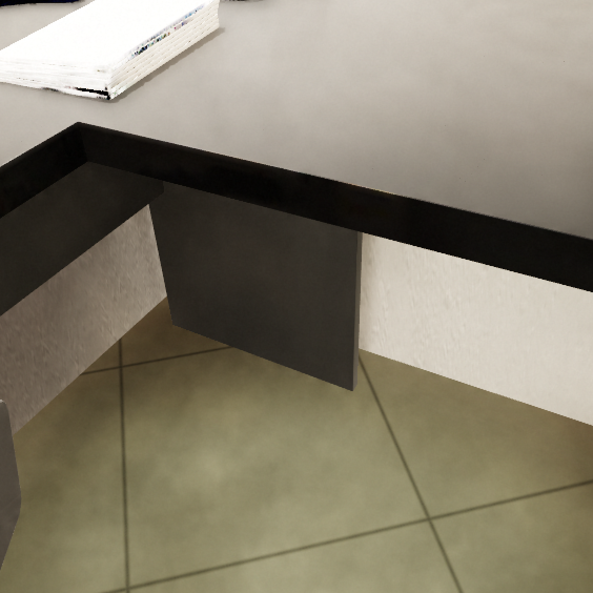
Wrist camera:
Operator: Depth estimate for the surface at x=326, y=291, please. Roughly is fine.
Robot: Around 91 cm.
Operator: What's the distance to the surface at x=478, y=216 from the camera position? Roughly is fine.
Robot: Around 28 cm.
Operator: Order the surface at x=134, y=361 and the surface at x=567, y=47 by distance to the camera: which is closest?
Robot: The surface at x=567, y=47.
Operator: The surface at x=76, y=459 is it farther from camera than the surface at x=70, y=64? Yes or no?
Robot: Yes.
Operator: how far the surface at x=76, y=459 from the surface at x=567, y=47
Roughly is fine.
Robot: Around 80 cm.
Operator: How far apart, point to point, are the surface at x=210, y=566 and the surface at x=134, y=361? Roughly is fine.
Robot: Around 39 cm.
